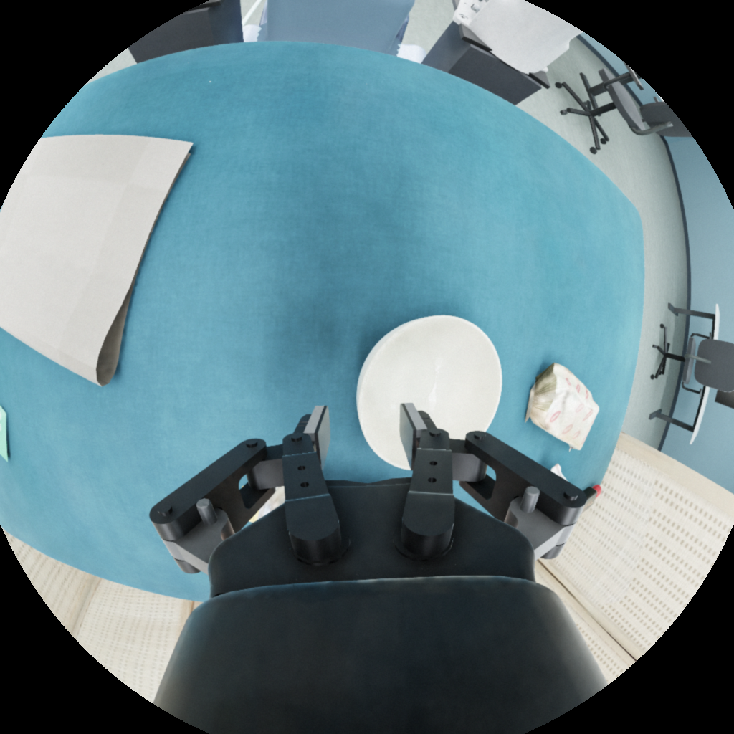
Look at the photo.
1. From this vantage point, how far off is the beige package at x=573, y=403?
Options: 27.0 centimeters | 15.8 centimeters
27.0 centimeters
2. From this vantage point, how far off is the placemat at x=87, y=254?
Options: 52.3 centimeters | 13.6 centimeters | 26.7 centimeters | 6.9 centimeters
13.6 centimeters
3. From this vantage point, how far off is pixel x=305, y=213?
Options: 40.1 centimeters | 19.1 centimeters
19.1 centimeters
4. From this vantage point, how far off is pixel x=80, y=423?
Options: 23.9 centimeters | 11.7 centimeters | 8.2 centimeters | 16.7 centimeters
16.7 centimeters
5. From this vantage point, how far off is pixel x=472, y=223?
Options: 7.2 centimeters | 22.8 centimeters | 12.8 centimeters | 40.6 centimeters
22.8 centimeters
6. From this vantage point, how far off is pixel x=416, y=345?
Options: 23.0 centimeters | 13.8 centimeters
23.0 centimeters
